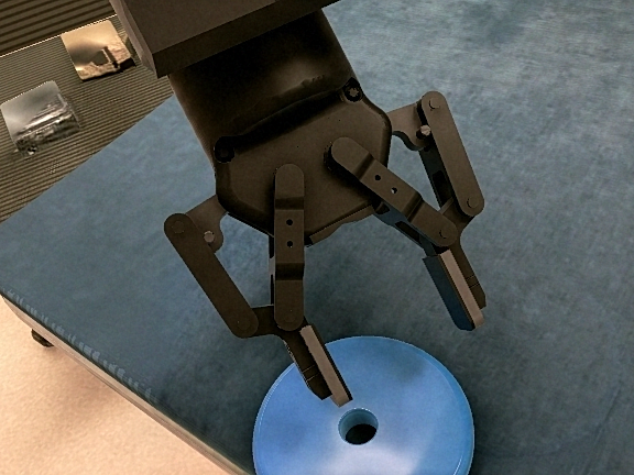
Measured from the camera, the tan block near column 104, row 41 is 126 cm away.
Weighing the surface at column 84, row 91 against the surface at column 503, row 399 for camera distance, the nearer is the surface at column 503, row 399.
The range from the camera to the silver-grey block near column 24, row 117 is 111 cm.
The surface at column 240, row 90 has a depth from the camera of 26 cm.
distance from the tan block near column 104, row 41 to the silver-grey block near column 24, row 117 is roughly 24 cm
Between the surface at column 382, row 340 and the surface at column 164, row 252, the object deeper in the scene is the surface at column 164, row 252.
Relative to the camera, the surface at column 79, row 34 sits at a depth of 130 cm.
The surface at column 250, row 210 lies at roughly 28 cm from the camera.
